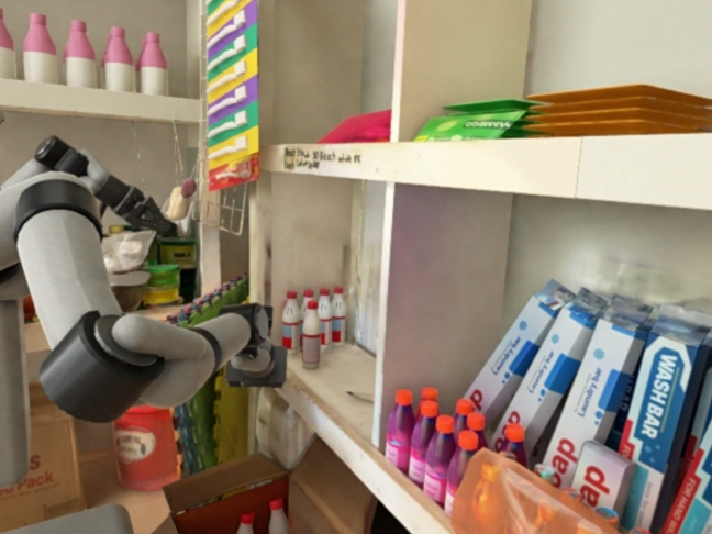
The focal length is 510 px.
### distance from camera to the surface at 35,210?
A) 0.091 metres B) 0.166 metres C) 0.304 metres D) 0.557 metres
D) 0.557 metres

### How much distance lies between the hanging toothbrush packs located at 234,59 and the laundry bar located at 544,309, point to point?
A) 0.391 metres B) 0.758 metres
B) 0.758 metres

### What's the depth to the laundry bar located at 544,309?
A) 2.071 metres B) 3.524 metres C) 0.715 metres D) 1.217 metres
C) 0.715 metres

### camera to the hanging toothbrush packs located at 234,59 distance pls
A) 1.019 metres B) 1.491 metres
A) 1.019 metres

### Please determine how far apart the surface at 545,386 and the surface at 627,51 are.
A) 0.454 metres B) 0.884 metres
A) 0.454 metres

